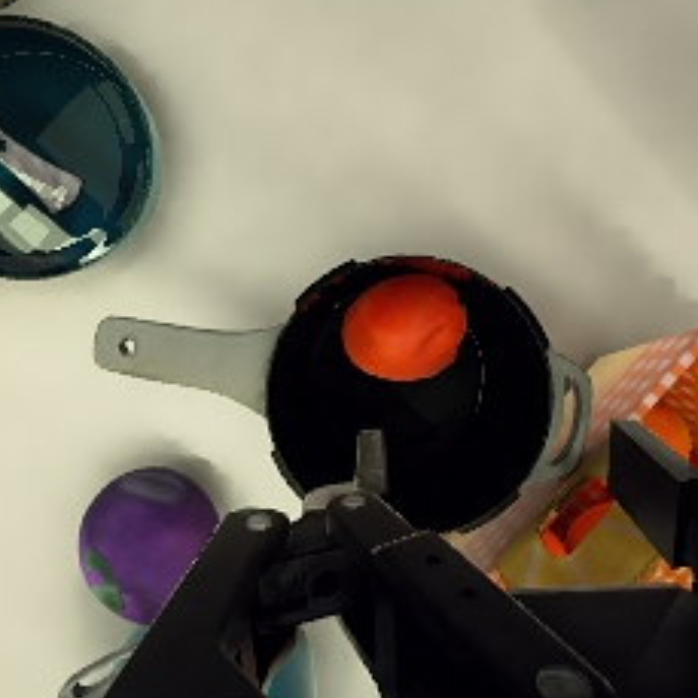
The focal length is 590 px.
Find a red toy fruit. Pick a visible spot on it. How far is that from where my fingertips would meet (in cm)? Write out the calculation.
Where the fingertips would meet: pixel (491, 451), depth ~ 17.0 cm
Red toy fruit: pixel (403, 333), depth ~ 25.4 cm
Ahead = object depth - fingertip depth = 25.4 - 17.0 = 8.4 cm
Right of the fingertips ~ -1.8 cm
Down from the fingertips ~ -3.6 cm
Straight-line distance = sqrt(ahead**2 + right**2 + down**2) = sqrt(8.4**2 + (-1.8)**2 + (-3.6)**2) = 9.3 cm
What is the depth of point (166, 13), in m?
0.284
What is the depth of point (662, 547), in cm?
13.3
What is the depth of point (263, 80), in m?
0.292
